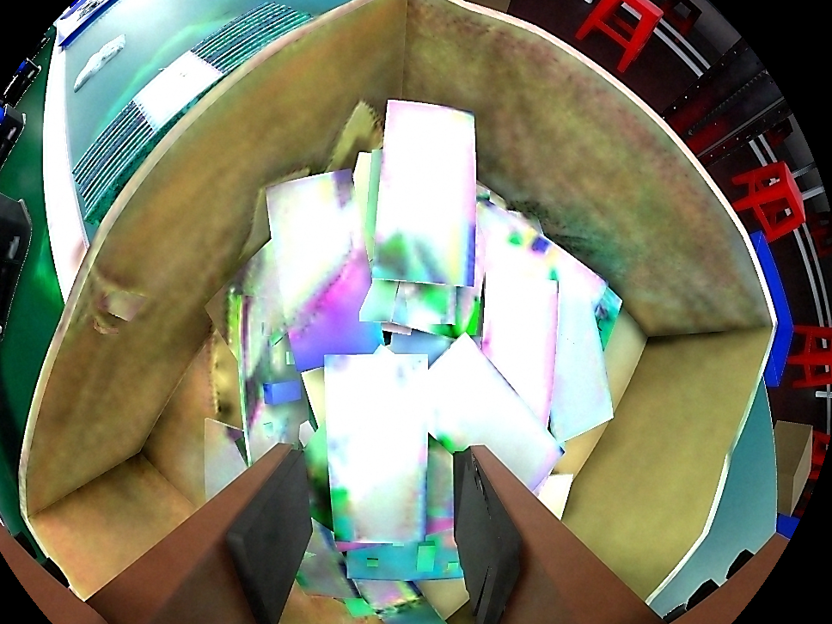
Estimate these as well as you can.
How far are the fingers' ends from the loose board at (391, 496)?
Approx. 11 mm

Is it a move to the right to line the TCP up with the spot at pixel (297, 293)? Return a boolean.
False

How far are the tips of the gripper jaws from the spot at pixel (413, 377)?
Approx. 32 mm

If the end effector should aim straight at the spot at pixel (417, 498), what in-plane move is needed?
10 mm to the right, 6 mm down

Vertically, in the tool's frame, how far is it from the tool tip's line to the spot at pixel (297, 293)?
51 mm up

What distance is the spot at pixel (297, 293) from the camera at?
Approx. 87 mm

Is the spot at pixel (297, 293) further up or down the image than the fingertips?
Up

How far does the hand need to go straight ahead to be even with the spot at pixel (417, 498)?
Approx. 9 mm

